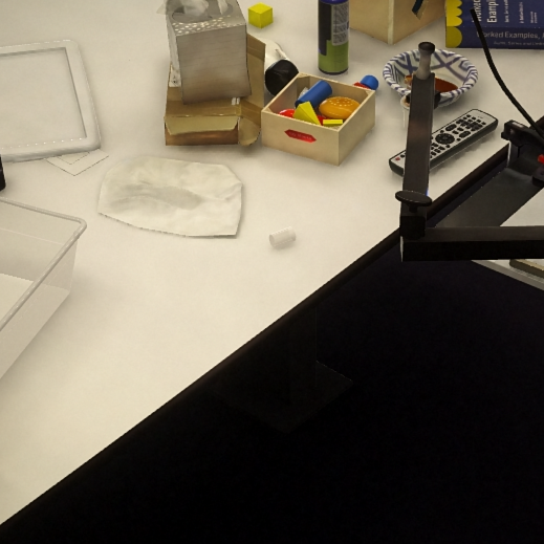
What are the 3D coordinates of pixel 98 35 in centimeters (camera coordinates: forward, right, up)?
(307.5, -29.4, 40.0)

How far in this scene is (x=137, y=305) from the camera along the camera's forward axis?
2.481 metres

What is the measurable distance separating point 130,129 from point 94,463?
2.447 feet

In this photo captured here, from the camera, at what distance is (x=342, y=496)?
324.9cm

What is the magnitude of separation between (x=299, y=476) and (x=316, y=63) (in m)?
0.774

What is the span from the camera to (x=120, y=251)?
2582 mm

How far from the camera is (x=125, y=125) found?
284.7 cm

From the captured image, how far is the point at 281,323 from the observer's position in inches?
97.05

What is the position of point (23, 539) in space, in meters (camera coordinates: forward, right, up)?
(3.175, -0.434, -0.467)

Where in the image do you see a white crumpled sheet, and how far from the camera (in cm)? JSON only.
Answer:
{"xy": [205, 192], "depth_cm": 269.2}

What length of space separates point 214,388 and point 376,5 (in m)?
0.854

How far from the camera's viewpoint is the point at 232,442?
3366mm

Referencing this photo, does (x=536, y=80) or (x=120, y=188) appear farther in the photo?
(x=536, y=80)

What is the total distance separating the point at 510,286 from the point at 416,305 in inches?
8.13

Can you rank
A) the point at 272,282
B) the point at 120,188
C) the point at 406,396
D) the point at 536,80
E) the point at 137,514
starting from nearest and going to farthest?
1. the point at 272,282
2. the point at 120,188
3. the point at 536,80
4. the point at 137,514
5. the point at 406,396

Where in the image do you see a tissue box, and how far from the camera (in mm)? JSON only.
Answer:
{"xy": [207, 71], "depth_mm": 2767}

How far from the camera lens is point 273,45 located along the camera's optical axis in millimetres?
3031

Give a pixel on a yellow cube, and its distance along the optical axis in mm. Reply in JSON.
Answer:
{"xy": [262, 13], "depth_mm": 3069}

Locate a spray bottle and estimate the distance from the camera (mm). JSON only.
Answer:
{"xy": [327, 39], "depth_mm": 2918}

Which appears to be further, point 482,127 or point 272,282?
point 482,127

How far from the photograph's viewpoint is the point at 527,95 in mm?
2902
